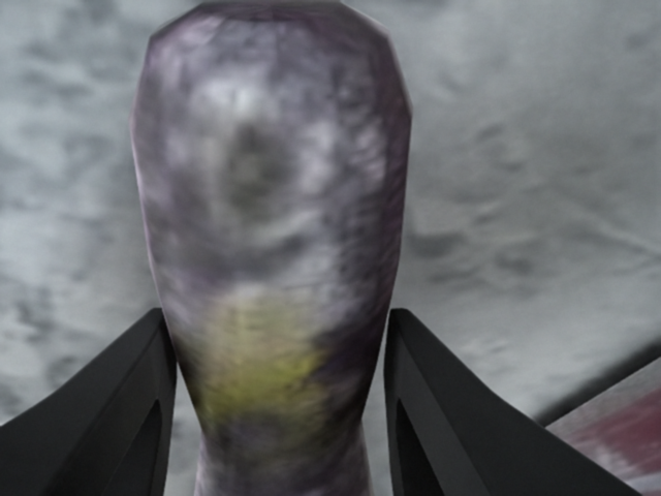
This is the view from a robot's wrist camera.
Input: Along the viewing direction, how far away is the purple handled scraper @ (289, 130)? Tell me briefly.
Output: From where the picture was taken, the purple handled scraper @ (289, 130) is about 77 millimeters away.
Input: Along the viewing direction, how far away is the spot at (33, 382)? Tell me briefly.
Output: From where the picture was taken, the spot at (33, 382) is about 154 millimeters away.
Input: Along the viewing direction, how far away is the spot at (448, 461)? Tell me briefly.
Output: From where the picture was taken, the spot at (448, 461) is about 77 millimeters away.
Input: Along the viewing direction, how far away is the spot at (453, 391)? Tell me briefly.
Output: From where the picture was taken, the spot at (453, 391) is about 83 millimeters away.
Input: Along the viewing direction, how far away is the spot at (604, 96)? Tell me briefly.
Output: From where the picture was taken, the spot at (604, 96) is about 127 millimeters away.
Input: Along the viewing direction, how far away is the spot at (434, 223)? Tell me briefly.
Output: From where the picture was taken, the spot at (434, 223) is about 140 millimeters away.
